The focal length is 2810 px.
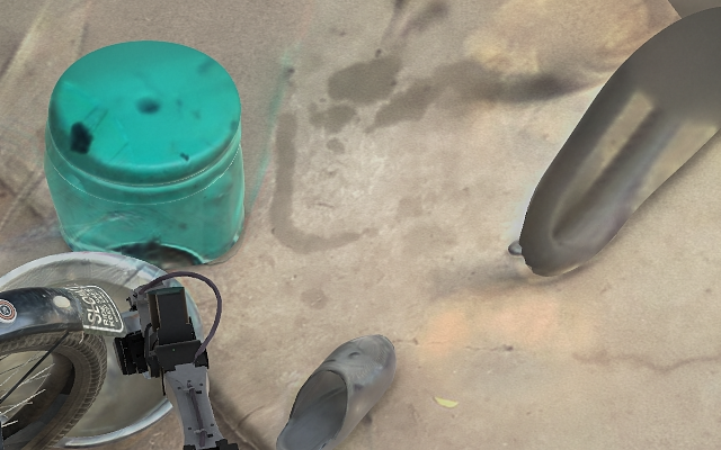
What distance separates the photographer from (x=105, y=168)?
440.9 cm

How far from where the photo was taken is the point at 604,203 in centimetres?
465.9

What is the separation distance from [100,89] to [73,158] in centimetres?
14.6

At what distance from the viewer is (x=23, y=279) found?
4.51 m

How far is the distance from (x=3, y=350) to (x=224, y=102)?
840mm

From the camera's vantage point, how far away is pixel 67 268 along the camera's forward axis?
4.53m

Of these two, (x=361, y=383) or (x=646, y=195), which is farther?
(x=646, y=195)

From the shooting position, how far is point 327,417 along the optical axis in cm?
441.2

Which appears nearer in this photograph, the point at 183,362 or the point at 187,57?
the point at 183,362

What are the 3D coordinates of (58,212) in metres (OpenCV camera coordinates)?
(-0.496, -0.021, 4.610)

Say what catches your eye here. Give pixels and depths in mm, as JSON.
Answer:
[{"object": "grey sandal", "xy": [321, 426], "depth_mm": 4398}, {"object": "black bicycle", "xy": [68, 333], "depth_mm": 3869}]

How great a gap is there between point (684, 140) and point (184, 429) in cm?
121.3

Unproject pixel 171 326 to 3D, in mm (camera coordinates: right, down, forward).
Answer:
(-278, 150, 4140)

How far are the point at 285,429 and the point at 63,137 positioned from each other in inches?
22.85

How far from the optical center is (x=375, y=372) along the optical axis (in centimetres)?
442.1

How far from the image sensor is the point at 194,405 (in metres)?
3.99

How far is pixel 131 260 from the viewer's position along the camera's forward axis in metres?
4.53
